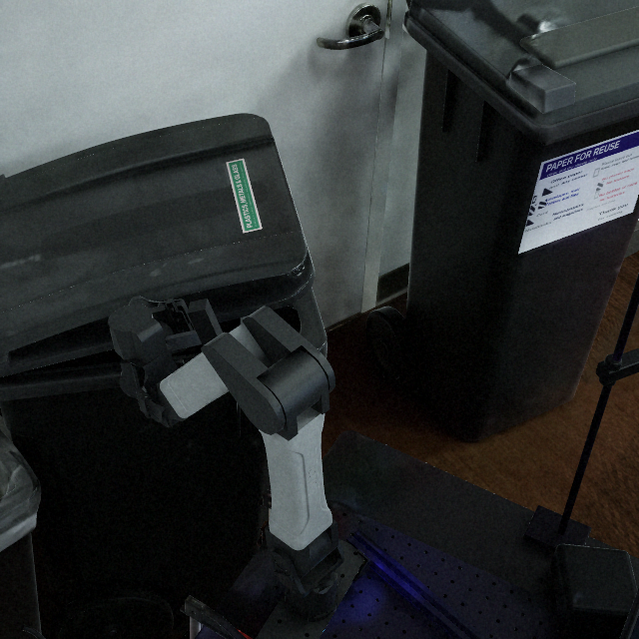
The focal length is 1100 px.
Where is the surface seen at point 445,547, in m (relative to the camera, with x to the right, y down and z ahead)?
(0.178, 0.321, 1.545)

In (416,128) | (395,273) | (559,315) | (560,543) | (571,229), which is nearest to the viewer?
(560,543)

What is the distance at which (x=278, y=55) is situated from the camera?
7.435ft

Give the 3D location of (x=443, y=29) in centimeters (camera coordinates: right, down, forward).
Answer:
(23.7, -55.4, 209.3)

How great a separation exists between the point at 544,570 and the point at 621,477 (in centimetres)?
118.8

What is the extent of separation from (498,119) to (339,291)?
90.8cm

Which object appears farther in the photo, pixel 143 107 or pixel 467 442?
pixel 467 442

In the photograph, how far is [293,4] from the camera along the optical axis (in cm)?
220.9

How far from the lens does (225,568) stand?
2.140 metres

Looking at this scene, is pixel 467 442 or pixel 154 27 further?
pixel 467 442

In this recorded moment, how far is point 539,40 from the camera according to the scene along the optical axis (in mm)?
2032

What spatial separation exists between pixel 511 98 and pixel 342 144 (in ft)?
2.136

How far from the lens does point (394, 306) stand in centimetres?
304.1

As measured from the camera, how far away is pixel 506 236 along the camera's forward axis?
2215 millimetres

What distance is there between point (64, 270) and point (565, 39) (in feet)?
3.340

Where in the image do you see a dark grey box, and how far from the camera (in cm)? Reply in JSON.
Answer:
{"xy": [583, 575], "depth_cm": 145.2}

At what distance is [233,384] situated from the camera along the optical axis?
119.5cm

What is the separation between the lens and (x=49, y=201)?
1.830 meters
